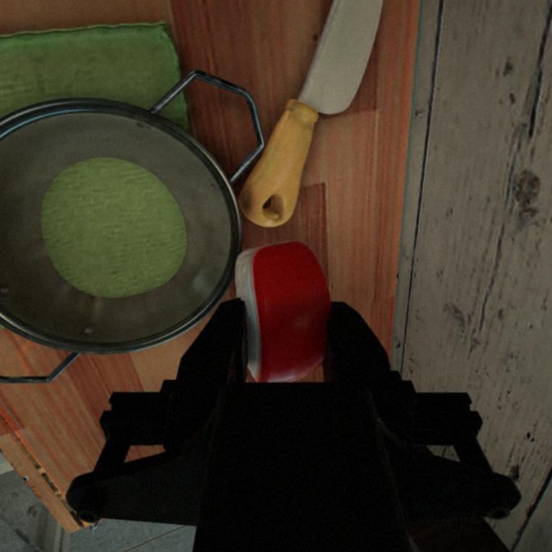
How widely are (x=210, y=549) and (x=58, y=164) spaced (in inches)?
5.61

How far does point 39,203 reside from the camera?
5.81 inches

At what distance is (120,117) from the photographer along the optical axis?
0.125m

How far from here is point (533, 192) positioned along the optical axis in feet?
0.465

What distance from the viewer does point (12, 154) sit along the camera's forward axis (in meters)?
0.127

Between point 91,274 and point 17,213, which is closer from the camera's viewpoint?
point 17,213

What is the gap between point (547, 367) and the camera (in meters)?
0.156

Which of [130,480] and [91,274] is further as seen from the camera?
[91,274]

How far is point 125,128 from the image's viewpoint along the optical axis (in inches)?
5.38

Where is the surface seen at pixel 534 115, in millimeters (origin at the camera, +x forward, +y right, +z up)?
(134, 91, 57)

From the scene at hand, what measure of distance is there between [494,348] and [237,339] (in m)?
0.135

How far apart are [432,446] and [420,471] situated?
0.682 feet

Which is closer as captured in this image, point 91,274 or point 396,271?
point 91,274

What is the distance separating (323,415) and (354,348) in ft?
0.170

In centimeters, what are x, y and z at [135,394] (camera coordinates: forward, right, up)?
(10.7, -3.9, -3.3)

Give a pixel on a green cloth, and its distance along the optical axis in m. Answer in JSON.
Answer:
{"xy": [97, 243], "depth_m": 0.161}

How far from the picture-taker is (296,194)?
17.7 cm

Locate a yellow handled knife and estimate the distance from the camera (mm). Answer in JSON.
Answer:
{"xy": [348, 50], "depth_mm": 162}

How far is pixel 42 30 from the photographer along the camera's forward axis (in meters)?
0.128

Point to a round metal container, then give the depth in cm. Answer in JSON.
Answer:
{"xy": [31, 281], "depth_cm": 15.1}
